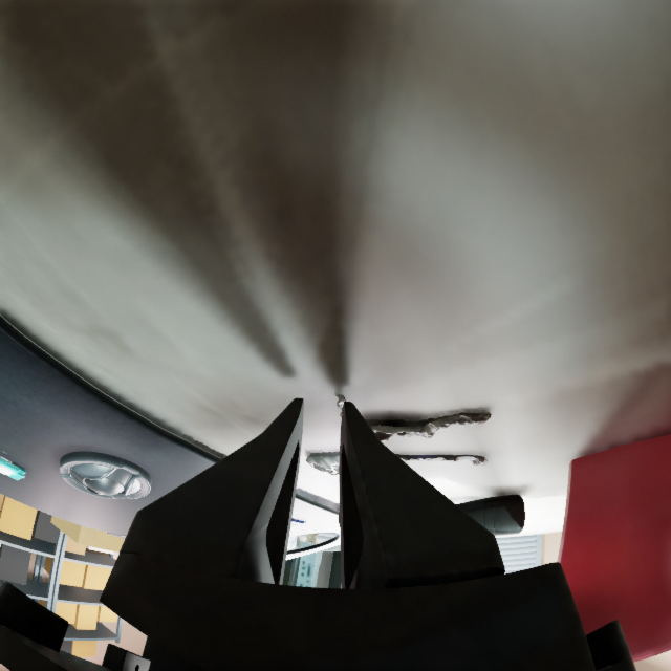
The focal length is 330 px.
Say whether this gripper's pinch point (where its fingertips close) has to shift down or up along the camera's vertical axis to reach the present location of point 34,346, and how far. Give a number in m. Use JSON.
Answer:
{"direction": "up", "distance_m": 0.022}

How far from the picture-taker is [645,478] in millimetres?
120

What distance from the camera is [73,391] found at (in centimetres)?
15.0

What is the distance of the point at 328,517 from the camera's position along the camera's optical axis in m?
0.422

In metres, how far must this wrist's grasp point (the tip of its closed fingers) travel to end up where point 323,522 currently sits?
0.408

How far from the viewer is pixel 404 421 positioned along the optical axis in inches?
5.00

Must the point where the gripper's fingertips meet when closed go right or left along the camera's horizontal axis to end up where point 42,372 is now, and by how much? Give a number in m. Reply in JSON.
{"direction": "left", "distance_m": 0.160}

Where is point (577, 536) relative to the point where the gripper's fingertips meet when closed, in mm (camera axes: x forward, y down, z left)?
(14, 88, -144)

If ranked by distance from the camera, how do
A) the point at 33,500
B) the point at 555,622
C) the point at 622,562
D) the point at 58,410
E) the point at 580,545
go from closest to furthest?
the point at 555,622 → the point at 622,562 → the point at 580,545 → the point at 58,410 → the point at 33,500

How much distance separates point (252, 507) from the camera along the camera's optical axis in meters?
0.048

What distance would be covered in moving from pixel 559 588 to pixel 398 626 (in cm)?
2.5

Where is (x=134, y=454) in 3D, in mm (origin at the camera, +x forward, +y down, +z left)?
(206, 89, 150)

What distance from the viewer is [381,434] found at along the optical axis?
13.4 cm

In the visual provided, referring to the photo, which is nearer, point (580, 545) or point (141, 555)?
point (141, 555)

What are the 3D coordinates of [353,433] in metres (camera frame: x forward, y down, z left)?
(0.084, 0.026, -0.005)

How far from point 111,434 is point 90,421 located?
0.74 inches

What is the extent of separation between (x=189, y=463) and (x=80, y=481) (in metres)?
0.108

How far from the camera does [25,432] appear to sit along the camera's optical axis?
16.0 centimetres

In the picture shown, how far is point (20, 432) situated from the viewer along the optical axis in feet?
0.521

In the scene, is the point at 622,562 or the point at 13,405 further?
the point at 13,405

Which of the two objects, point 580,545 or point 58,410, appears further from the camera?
point 58,410

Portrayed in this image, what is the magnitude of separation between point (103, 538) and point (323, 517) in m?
0.864

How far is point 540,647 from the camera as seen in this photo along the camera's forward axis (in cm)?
2.4

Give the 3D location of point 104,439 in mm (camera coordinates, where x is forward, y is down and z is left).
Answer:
(186, 74, 163)

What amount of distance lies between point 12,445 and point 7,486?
12.7 centimetres

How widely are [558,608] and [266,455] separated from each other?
6.3 cm

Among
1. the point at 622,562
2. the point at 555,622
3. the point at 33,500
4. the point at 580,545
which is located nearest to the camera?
the point at 555,622
